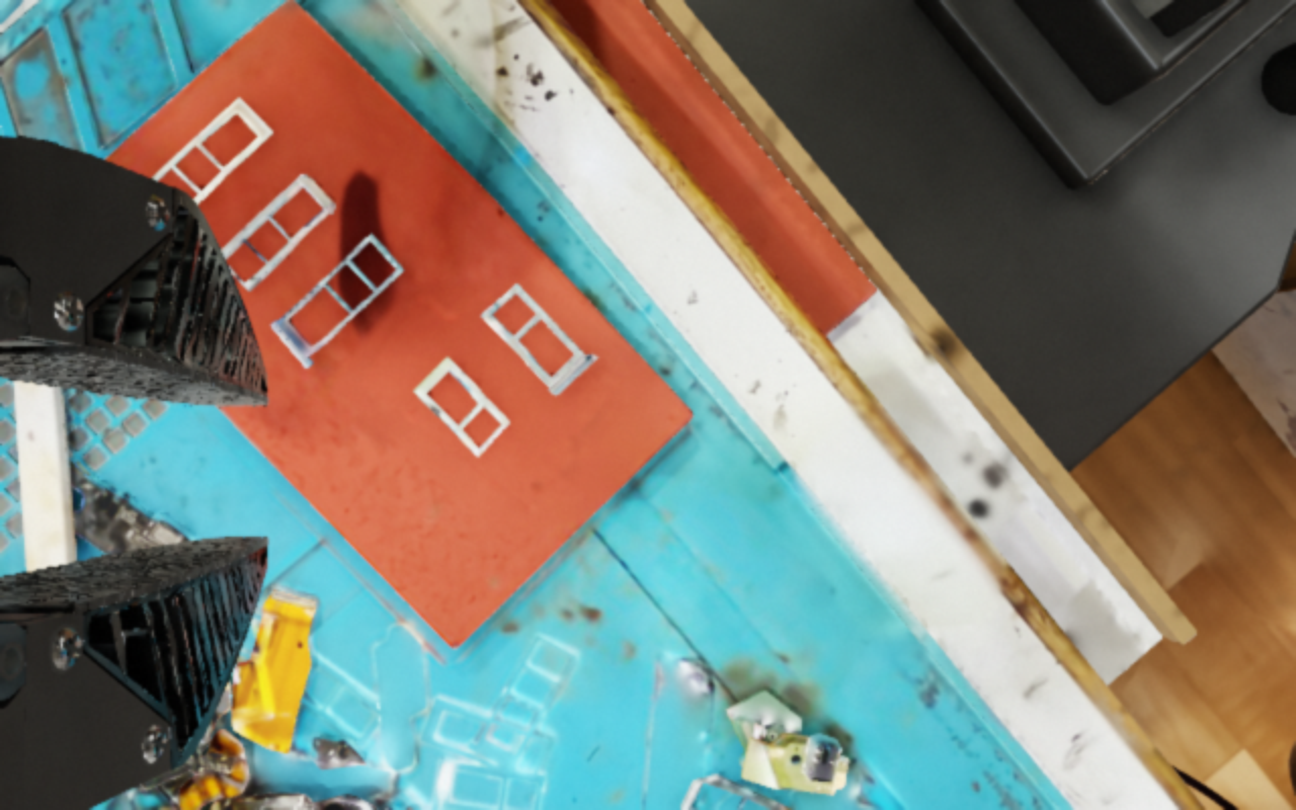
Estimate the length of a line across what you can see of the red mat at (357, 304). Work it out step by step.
True size ≈ 17.6 cm
Opposite edges: (162, 105), (577, 530)
Size in the image = √((577 - 162)² + (530 - 105)²) = 594 px
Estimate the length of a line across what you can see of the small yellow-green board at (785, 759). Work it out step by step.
True size ≈ 3.3 cm
Opposite edges: (745, 753), (848, 769)
Size in the image = √((848 - 745)² + (769 - 753)²) = 104 px
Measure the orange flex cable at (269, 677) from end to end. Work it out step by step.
True size ≈ 4.6 cm
Opposite edges: (254, 741), (291, 593)
Size in the image = √((291 - 254)² + (741 - 593)²) = 153 px
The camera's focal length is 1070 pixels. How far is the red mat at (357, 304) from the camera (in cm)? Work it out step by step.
Depth = focal length × true size / size in the image = 1070 × 17.6 / 594 = 31.7 cm
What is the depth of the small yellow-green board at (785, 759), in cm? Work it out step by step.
Depth = focal length × true size / size in the image = 1070 × 3.3 / 104 = 34.0 cm
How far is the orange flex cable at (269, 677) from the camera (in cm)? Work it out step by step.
Depth = focal length × true size / size in the image = 1070 × 4.6 / 153 = 32.2 cm
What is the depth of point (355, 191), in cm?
31.9
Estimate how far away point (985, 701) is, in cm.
33.6
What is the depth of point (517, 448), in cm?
32.3
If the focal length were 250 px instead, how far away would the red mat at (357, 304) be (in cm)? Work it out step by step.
Depth = focal length × true size / size in the image = 250 × 17.6 / 594 = 7.4 cm
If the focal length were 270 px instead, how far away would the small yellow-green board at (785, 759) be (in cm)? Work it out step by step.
Depth = focal length × true size / size in the image = 270 × 3.3 / 104 = 8.6 cm
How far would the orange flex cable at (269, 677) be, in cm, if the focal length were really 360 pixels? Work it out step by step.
Depth = focal length × true size / size in the image = 360 × 4.6 / 153 = 10.8 cm
